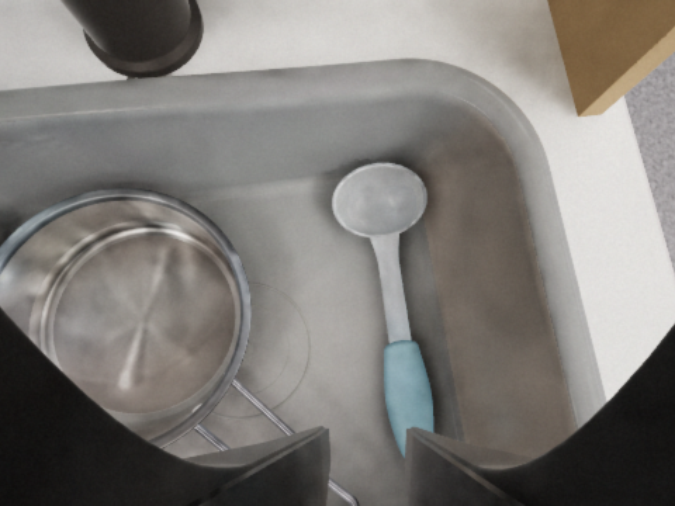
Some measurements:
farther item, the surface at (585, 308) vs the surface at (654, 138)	The surface at (654, 138).
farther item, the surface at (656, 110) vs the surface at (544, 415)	The surface at (656, 110).
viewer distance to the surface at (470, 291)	170 mm.
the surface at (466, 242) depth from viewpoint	170 mm.
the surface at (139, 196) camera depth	177 mm.
